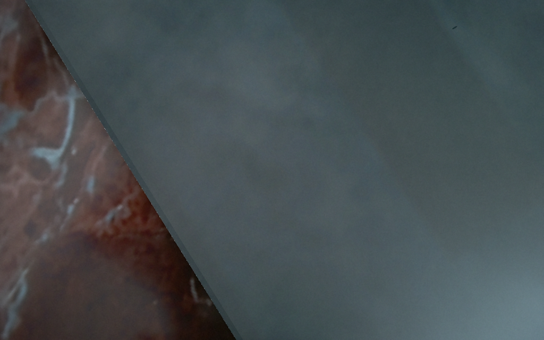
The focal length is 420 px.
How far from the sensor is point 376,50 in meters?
0.075

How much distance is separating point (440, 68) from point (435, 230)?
0.095 ft

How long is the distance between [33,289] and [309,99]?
76mm

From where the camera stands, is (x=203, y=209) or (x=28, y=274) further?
(x=28, y=274)

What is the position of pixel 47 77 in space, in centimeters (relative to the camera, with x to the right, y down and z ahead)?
(-5.4, -2.2, 9.9)

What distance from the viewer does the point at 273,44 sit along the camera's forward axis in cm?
7.5

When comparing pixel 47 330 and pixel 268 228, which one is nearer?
pixel 268 228

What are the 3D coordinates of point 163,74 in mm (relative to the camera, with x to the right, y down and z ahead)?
(-19, -17, 74)

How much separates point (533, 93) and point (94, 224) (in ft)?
0.312

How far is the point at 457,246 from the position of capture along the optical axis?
7.3 cm

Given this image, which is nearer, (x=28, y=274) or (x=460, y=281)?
(x=460, y=281)

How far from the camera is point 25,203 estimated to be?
0.317 feet

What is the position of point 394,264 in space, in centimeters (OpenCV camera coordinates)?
(2.1, 1.6, 7.2)

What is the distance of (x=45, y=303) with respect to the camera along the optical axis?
95 millimetres

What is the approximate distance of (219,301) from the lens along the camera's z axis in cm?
7.1

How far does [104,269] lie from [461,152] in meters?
0.080

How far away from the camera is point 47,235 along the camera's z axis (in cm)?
9.6

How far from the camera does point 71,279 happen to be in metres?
0.096

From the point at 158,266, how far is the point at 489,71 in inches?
3.16

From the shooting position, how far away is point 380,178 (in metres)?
0.073

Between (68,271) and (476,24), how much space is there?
100 mm
